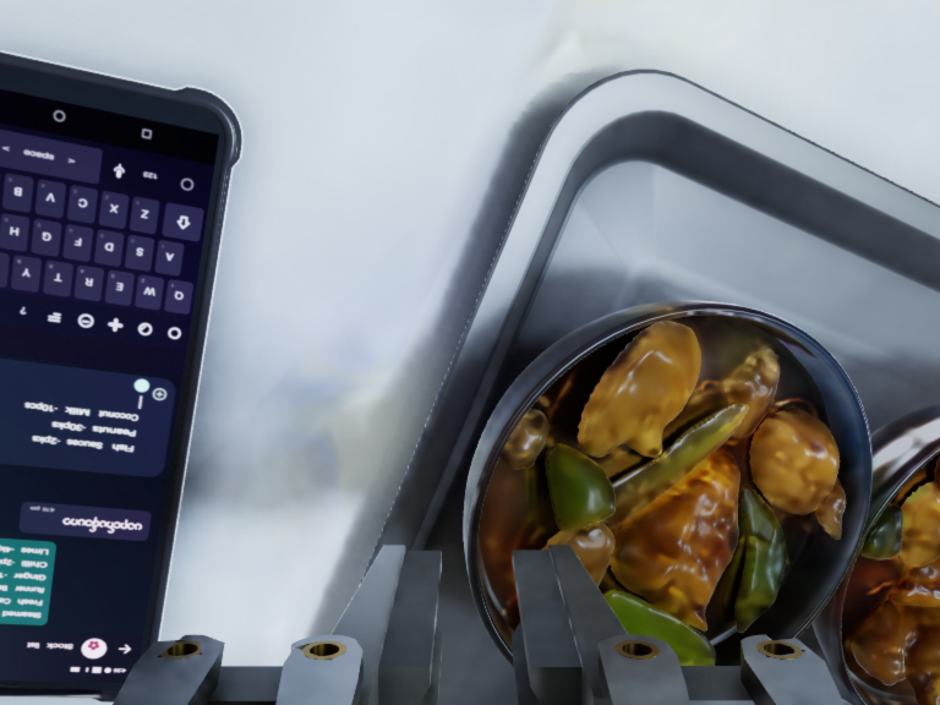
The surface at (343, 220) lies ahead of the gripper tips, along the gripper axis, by 5.6 cm.
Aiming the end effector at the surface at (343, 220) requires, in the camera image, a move up.
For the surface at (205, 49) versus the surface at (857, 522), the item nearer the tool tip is the surface at (857, 522).
